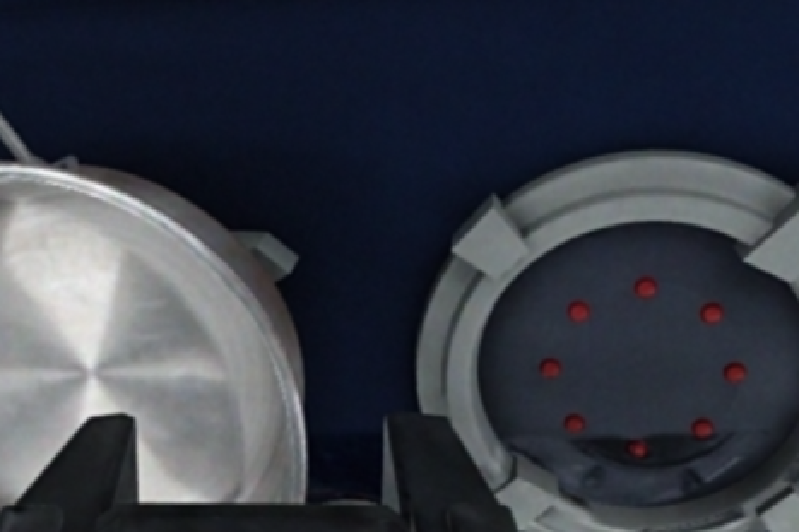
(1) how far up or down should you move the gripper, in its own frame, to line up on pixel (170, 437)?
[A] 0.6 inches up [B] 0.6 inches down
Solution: B
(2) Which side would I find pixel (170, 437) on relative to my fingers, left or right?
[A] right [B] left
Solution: B
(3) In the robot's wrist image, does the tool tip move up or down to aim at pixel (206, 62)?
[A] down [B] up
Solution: B
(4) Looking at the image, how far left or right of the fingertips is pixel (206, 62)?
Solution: 0.4 inches left.
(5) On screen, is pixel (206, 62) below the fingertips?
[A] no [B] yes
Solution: A
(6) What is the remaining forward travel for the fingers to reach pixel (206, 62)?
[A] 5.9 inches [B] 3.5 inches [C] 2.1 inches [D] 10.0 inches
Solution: C
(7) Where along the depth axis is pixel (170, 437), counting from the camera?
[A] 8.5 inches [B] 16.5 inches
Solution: A
